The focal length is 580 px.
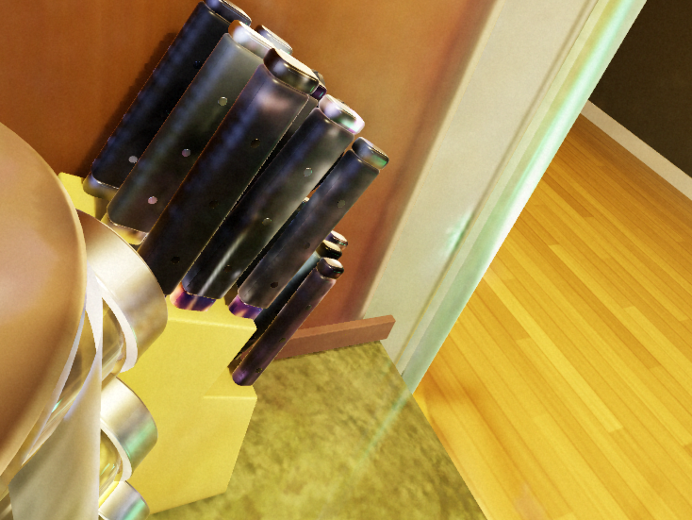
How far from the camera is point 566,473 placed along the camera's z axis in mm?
1699

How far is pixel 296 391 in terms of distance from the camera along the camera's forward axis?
0.505 m

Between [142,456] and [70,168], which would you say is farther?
[70,168]

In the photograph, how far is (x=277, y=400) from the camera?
19.37 inches

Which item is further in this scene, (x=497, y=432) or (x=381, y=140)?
(x=497, y=432)

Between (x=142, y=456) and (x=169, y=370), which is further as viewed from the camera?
(x=169, y=370)

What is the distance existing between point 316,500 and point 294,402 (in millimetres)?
87

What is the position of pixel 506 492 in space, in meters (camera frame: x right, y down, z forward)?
(0.440, 0.635, 1.590)

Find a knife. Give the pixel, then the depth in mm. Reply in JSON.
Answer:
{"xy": [370, 158], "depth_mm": 254}

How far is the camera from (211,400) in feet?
1.065

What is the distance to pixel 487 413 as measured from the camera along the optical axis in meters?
1.783

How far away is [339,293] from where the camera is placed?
513 millimetres

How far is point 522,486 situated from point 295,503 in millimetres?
1379

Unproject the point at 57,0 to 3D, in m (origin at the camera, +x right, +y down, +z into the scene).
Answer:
(-0.131, -0.118, 0.264)

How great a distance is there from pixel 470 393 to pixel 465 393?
20 millimetres

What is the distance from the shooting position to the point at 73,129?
30.8cm

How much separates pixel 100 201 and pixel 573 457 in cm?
177.4

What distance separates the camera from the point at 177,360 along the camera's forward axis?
0.938ft
